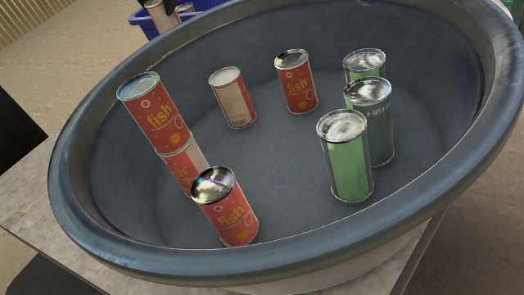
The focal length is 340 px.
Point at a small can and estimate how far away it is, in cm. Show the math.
Position in the image: (350, 145)
Endpoints: (325, 159), (369, 153)
Apparent size = sqrt((369 - 325)^2 + (159 - 153)^2) = 44 px
Actual size ≈ 4.6 cm
Distance from the camera = focal length * actual size / apparent size = 340 * 4.6 / 44 = 35.5 cm
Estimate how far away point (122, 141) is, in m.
0.490
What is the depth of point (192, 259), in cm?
23.1
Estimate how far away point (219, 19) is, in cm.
58.7
